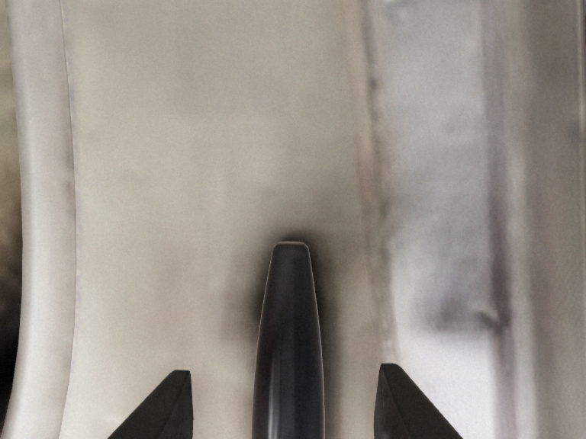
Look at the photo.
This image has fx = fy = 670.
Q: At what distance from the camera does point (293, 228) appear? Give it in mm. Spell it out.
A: One hundred twenty-five millimetres.
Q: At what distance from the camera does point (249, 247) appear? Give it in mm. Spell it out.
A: One hundred twenty-six millimetres.
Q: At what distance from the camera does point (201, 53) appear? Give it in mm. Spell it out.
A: One hundred seventeen millimetres.
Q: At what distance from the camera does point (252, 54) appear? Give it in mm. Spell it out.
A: One hundred seventeen millimetres.
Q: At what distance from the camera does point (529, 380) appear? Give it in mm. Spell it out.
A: One hundred twenty-four millimetres.
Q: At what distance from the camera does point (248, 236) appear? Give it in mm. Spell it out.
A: One hundred twenty-five millimetres.
